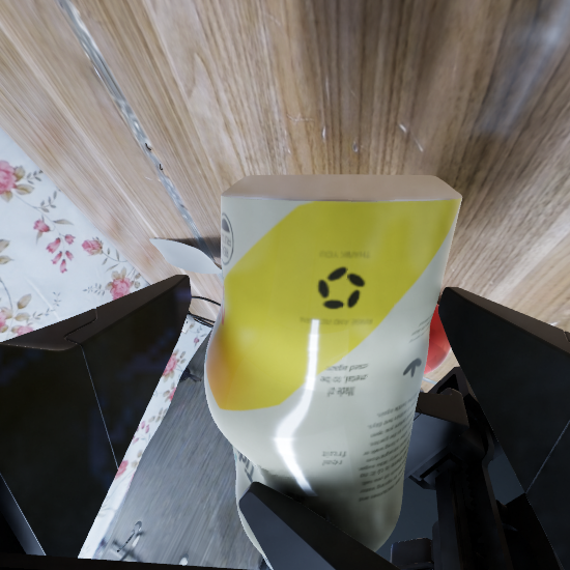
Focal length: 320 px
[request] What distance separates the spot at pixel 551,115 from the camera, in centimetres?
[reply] 15.9 centimetres or so.
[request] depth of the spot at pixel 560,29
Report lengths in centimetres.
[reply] Approximately 13.2 centimetres.
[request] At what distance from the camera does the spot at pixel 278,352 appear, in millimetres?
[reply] It's 81 millimetres away.
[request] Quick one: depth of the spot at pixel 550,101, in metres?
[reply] Its depth is about 0.154 metres.
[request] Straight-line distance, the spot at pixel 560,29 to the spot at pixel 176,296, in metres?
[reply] About 0.190 metres apart.
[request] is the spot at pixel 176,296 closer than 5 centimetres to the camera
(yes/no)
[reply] no
